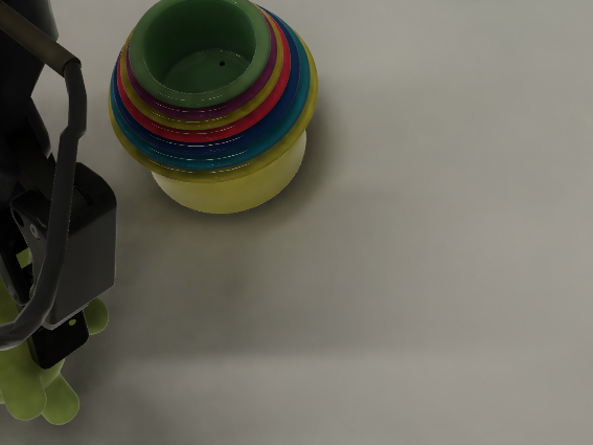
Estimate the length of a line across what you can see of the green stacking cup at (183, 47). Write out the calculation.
Actual size ≈ 5.5 cm
Edges: (128, 47), (270, 47)
Size in pixels = 270 - 128 = 142 px
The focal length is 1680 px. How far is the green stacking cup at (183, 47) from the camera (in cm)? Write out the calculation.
Distance = focal length * actual size / size in pixels = 1680 * 5.5 / 142 = 65.1 cm
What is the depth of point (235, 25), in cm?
66.8
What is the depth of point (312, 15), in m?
0.745
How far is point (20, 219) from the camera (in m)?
0.532
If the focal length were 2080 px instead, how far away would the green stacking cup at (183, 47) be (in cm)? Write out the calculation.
Distance = focal length * actual size / size in pixels = 2080 * 5.5 / 142 = 80.6 cm
